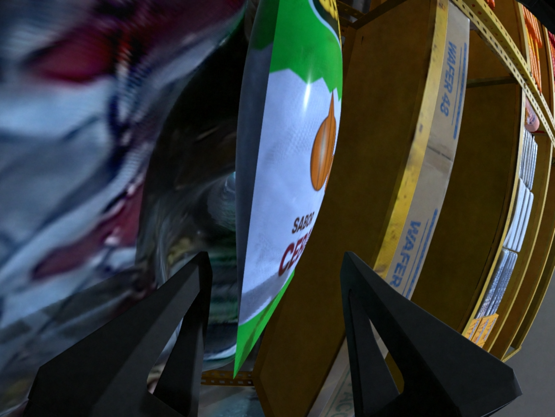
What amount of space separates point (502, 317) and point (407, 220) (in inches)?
29.72

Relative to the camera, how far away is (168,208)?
14.1 centimetres

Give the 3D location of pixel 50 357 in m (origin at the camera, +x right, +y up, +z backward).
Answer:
(-0.097, -0.064, -0.069)

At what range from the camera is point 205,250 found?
7.72 inches

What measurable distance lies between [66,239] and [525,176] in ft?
2.544

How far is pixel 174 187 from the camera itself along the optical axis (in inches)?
5.19

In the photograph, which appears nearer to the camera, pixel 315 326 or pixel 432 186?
pixel 432 186

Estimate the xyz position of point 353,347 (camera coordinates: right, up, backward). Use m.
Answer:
(0.027, -0.050, -0.083)

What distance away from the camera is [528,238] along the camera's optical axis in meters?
0.583

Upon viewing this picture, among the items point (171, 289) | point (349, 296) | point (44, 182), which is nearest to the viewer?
point (44, 182)

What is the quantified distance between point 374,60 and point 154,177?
1.591 feet

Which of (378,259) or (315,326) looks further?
(315,326)

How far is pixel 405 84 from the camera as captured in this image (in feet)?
1.118

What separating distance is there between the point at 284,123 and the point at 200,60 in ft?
0.120

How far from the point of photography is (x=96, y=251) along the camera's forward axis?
0.240ft

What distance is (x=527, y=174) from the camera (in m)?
0.442

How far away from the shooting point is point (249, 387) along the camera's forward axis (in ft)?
2.185

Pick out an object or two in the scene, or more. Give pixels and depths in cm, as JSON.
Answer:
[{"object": "yellow steel rack", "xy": [504, 61], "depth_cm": 33.5}, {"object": "snack bag", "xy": [304, 147], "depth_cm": 8.5}]
